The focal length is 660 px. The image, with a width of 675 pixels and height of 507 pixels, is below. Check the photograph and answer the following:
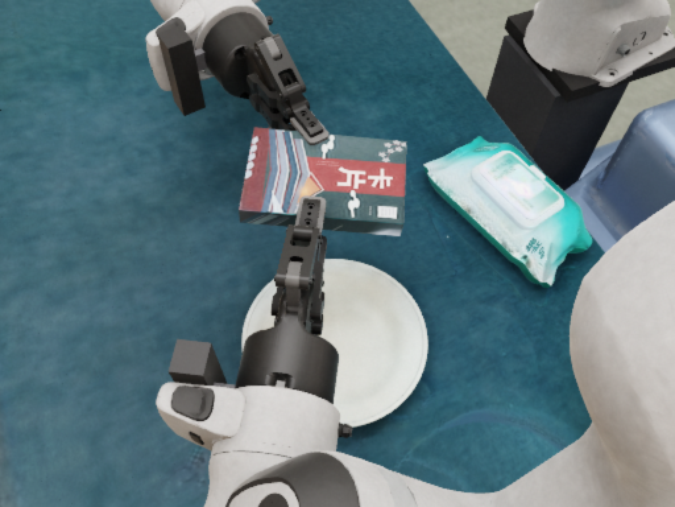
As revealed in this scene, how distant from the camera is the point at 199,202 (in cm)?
82.7

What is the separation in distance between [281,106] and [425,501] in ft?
1.276

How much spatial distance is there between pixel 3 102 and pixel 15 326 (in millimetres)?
355

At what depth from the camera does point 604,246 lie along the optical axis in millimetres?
1012

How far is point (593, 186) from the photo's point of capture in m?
1.033

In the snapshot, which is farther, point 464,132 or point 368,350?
point 464,132

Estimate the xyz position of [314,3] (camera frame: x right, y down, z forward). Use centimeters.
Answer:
(-3.6, -39.2, 104.1)

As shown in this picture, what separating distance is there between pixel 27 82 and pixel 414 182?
0.561m

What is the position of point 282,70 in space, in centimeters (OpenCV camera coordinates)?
(-5.1, -16.9, 61.4)

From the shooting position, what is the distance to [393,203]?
22.92 inches

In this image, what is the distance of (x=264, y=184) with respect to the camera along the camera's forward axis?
1.938ft

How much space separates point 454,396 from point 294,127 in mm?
323

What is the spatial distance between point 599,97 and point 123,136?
0.690 metres

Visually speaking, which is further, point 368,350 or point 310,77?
point 310,77

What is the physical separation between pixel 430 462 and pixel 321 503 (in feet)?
1.117

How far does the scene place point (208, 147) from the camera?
0.876 metres

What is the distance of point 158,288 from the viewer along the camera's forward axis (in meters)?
0.760

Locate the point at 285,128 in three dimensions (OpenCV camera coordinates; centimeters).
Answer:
(-5.1, -12.3, 65.3)

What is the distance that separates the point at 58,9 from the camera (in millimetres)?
1017

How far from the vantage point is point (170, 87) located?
704 millimetres

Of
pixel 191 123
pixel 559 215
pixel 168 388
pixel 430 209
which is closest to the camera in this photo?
pixel 168 388

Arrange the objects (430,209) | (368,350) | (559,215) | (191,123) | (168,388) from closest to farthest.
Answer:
(168,388) → (368,350) → (559,215) → (430,209) → (191,123)

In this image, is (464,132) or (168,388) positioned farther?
(464,132)
